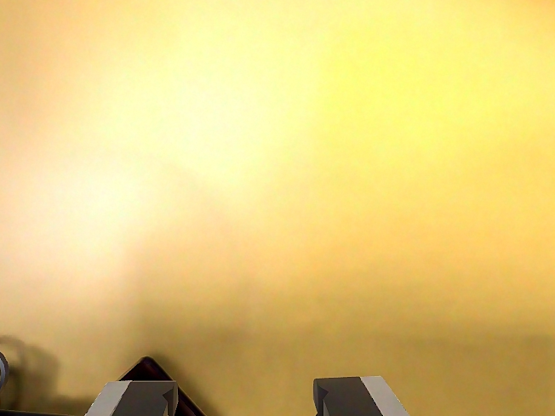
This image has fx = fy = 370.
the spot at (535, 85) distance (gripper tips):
15.3 centimeters.
